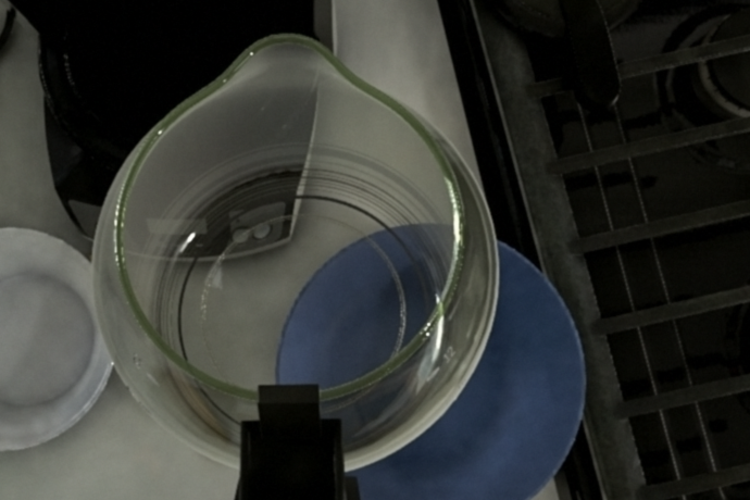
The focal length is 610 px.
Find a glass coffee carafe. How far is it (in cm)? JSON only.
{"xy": [347, 247], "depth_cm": 31.0}
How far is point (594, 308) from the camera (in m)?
0.371
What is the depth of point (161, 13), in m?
0.367
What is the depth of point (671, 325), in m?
0.413
